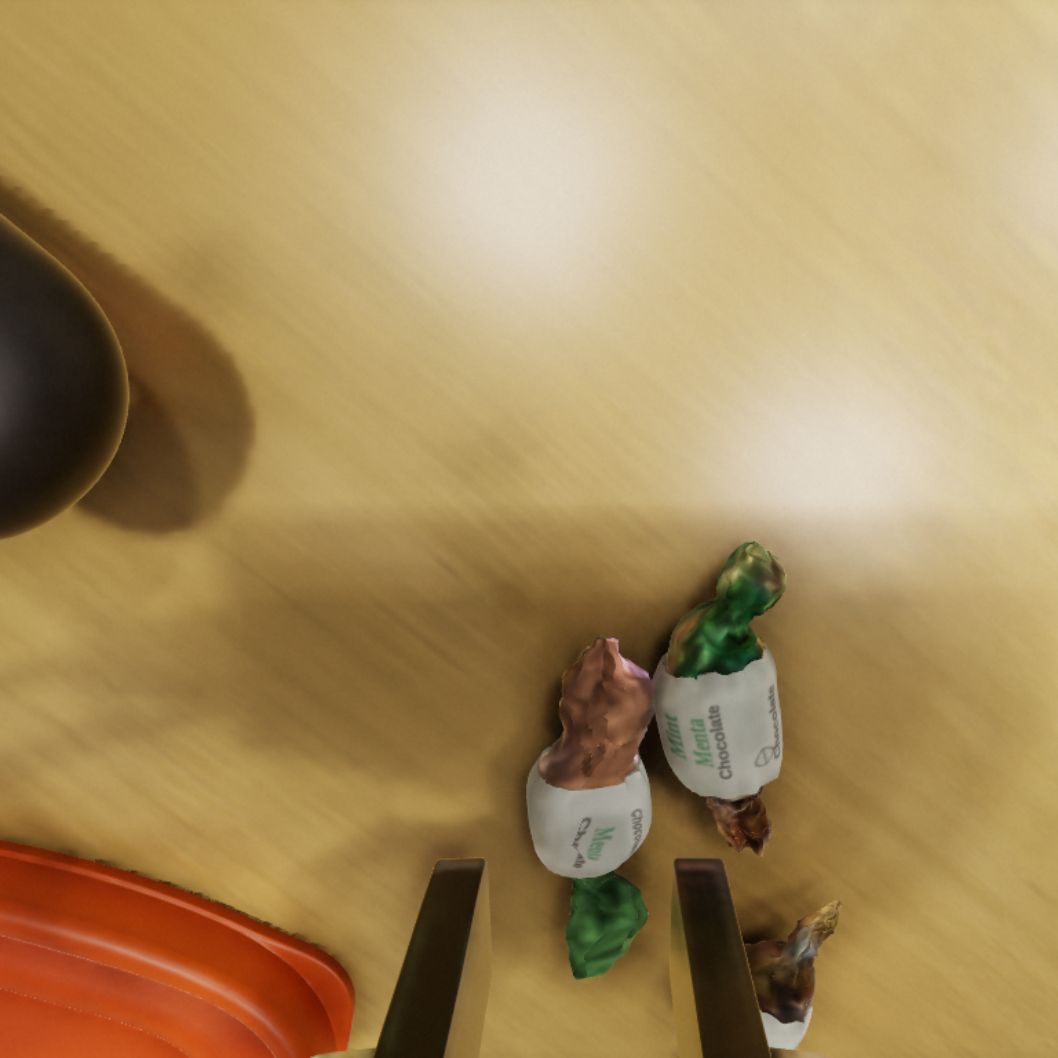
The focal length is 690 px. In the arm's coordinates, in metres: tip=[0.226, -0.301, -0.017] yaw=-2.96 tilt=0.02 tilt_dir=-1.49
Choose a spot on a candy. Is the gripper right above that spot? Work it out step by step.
Candy: pixel (595, 754)
Spot straight below the gripper: (582, 843)
Offset right in the image ~ 0.002 m
Offset up in the image ~ 0.016 m
Image right, in the arm's axes = (cos(yaw), sin(yaw)) = (cos(-2.96), sin(-2.96)) = (-0.984, -0.181)
Image up, in the arm's axes = (-sin(yaw), cos(yaw)) = (0.181, -0.984)
Move = offset right * image right + offset up * image up = 0.002 * (-0.984, -0.181) + 0.016 * (0.181, -0.984) = (0.001, -0.016) m
Target = tip + move = (0.226, -0.301) + (0.001, -0.016) = (0.227, -0.317) m
Distance to move = sqrt(0.001**2 + (-0.016)**2) = 0.016 m
Lined up (within 0.02 m)? 0.016 < 0.02, so yes
